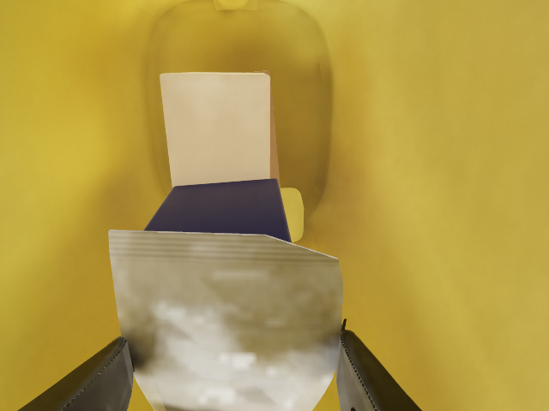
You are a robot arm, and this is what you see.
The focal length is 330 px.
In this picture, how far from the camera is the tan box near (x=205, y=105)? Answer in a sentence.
Its depth is about 0.174 metres.
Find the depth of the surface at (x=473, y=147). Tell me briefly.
Maybe 0.108 metres.
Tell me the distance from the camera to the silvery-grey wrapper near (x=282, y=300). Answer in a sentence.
The silvery-grey wrapper near (x=282, y=300) sits about 0.082 metres away.
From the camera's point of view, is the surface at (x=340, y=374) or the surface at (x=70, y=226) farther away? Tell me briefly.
the surface at (x=70, y=226)
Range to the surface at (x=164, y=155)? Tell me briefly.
Close to 0.341 metres.
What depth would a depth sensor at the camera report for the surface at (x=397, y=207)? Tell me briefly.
Roughly 0.170 metres from the viewpoint.
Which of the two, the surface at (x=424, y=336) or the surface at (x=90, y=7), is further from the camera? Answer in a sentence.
The surface at (x=90, y=7) is further away.
